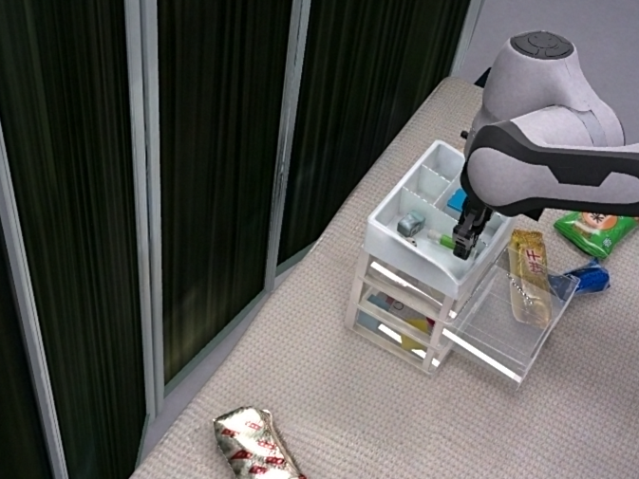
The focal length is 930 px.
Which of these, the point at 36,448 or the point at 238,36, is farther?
the point at 238,36

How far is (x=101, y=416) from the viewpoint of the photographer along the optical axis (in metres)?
1.512

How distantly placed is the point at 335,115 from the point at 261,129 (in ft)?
0.893

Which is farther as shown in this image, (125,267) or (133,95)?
(125,267)

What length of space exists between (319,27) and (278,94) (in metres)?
0.156

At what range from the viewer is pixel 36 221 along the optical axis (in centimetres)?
99.0

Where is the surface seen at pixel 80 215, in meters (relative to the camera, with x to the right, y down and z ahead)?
(-0.306, -0.030, 1.190)

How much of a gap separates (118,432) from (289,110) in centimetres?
74.6

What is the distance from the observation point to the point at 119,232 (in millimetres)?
1471

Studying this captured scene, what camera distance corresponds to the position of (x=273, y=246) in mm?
2283

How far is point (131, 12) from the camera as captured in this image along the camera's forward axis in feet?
4.298

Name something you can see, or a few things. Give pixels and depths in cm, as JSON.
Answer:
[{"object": "silver snack pack", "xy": [256, 433], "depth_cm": 125.5}]

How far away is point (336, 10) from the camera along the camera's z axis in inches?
74.33

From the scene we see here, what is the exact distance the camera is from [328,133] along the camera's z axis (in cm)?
216.3

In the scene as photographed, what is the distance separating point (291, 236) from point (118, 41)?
3.609 feet

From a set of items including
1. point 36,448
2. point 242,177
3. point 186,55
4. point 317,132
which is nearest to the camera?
point 36,448

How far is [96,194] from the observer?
1.268 metres

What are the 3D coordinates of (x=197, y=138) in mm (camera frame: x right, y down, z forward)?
(-221, -182, 1689)
